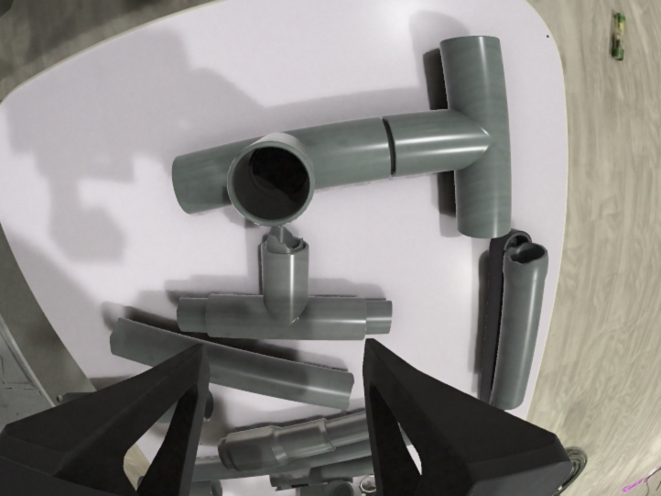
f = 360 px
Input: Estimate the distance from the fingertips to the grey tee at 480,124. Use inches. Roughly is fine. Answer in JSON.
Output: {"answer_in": 5}
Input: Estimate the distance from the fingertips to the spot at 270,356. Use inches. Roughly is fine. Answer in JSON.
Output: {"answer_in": 5}
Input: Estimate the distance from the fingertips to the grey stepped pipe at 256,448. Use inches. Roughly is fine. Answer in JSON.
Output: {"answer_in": 7}
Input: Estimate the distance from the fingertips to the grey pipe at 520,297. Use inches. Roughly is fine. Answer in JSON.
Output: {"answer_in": 6}
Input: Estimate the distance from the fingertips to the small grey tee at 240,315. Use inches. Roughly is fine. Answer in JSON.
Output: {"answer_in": 3}
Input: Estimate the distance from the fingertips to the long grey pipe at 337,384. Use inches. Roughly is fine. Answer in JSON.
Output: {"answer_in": 5}
